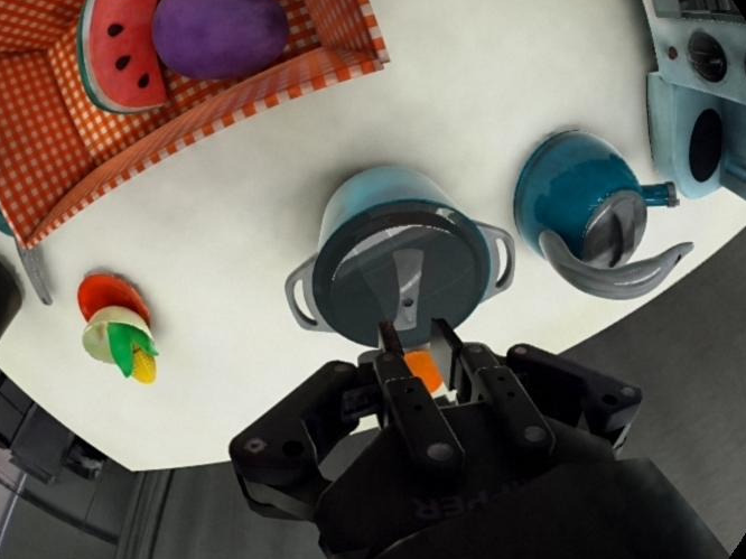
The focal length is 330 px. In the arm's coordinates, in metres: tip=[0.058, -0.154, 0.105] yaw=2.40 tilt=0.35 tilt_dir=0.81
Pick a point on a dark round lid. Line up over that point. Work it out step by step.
Dark round lid: pixel (363, 264)
Spot straight below the gripper: (403, 305)
Error right in the picture ≈ -0.023 m
Error up in the picture ≈ 0.024 m
Picture right, in the arm's axes = (cos(yaw), sin(yaw)) = (cos(2.40), sin(2.40)) = (-0.737, 0.675)
Picture up, in the arm's axes = (-sin(yaw), cos(yaw)) = (-0.675, -0.737)
Move = error right * picture right + error up * picture up = -0.023 * (-0.737, 0.675) + 0.024 * (-0.675, -0.737) = (0.001, -0.033) m
New position = tip + move = (0.058, -0.154) + (0.001, -0.033) = (0.059, -0.187) m
Length of the move = sqrt(0.001^2 + (-0.033)^2) = 0.033 m
Lined up to begin with (within 0.02 m)? 0.033 >= 0.02, so no
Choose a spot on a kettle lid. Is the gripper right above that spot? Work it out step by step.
Kettle lid: pixel (615, 224)
Spot straight below the gripper: (403, 305)
Error right in the picture ≈ 0.165 m
Error up in the picture ≈ 0.040 m
Picture right, in the arm's axes = (cos(yaw), sin(yaw)) = (cos(2.40), sin(2.40)) = (-0.737, 0.675)
Picture up, in the arm's axes = (-sin(yaw), cos(yaw)) = (-0.675, -0.737)
Move = error right * picture right + error up * picture up = 0.165 * (-0.737, 0.675) + 0.040 * (-0.675, -0.737) = (-0.149, 0.082) m
New position = tip + move = (0.058, -0.154) + (-0.149, 0.082) = (-0.091, -0.072) m
Length of the move = sqrt((-0.149)^2 + 0.082^2) = 0.170 m
Lined up (within 0.02 m)? 0.170 >= 0.02, so no
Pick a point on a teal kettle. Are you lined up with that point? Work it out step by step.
Teal kettle: pixel (544, 208)
Spot straight below the gripper: (403, 305)
Error right in the picture ≈ 0.121 m
Error up in the picture ≈ 0.035 m
Picture right, in the arm's axes = (cos(yaw), sin(yaw)) = (cos(2.40), sin(2.40)) = (-0.737, 0.675)
Picture up, in the arm's axes = (-sin(yaw), cos(yaw)) = (-0.675, -0.737)
Move = error right * picture right + error up * picture up = 0.121 * (-0.737, 0.675) + 0.035 * (-0.675, -0.737) = (-0.113, 0.056) m
New position = tip + move = (0.058, -0.154) + (-0.113, 0.056) = (-0.055, -0.098) m
Length of the move = sqrt((-0.113)^2 + 0.056^2) = 0.126 m
Lined up (within 0.02 m)? 0.126 >= 0.02, so no
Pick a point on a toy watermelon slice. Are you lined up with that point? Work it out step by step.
Toy watermelon slice: pixel (128, 50)
Spot straight below the gripper: (403, 305)
Error right in the picture ≈ -0.158 m
Error up in the picture ≈ 0.167 m
Picture right, in the arm's axes = (cos(yaw), sin(yaw)) = (cos(2.40), sin(2.40)) = (-0.737, 0.675)
Picture up, in the arm's axes = (-sin(yaw), cos(yaw)) = (-0.675, -0.737)
Move = error right * picture right + error up * picture up = -0.158 * (-0.737, 0.675) + 0.167 * (-0.675, -0.737) = (0.004, -0.230) m
New position = tip + move = (0.058, -0.154) + (0.004, -0.230) = (0.062, -0.384) m
Length of the move = sqrt(0.004^2 + (-0.230)^2) = 0.230 m
Lined up (within 0.02 m)? 0.230 >= 0.02, so no
